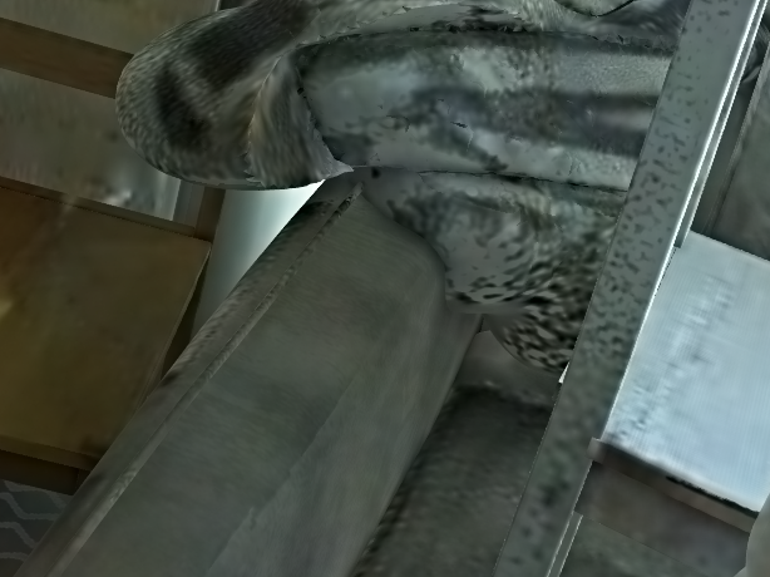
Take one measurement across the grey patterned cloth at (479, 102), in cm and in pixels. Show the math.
Actual span ≈ 9.8 cm
Edge pixels: (474, 173), (486, 30)
Span in pixels = sqrt((486 - 474)^2 + (173 - 30)^2) = 144 px
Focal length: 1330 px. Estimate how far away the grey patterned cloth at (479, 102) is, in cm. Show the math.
Distance from the camera = focal length * actual span / span in pixels = 1330 * 9.8 / 144 = 90.5 cm
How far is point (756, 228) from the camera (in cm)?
100.6
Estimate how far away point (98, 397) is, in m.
1.03
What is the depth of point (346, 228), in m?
0.87
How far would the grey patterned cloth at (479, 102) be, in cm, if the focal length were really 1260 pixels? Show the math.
Distance from the camera = focal length * actual span / span in pixels = 1260 * 9.8 / 144 = 85.8 cm
